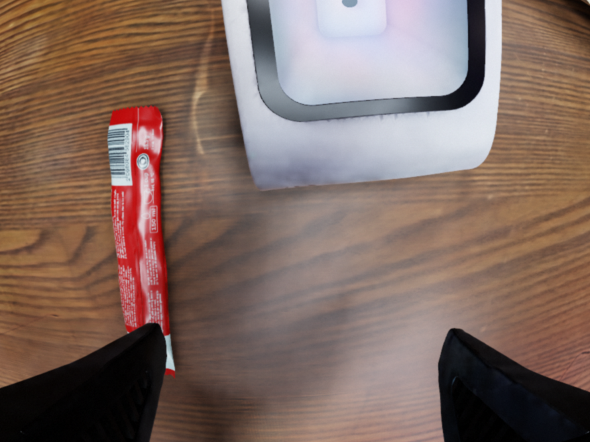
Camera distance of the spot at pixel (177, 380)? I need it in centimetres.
Approximately 19 cm
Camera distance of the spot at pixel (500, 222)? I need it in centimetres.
Approximately 17 cm
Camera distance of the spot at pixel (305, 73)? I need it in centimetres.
Approximately 11 cm
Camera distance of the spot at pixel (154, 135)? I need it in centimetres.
Approximately 16 cm
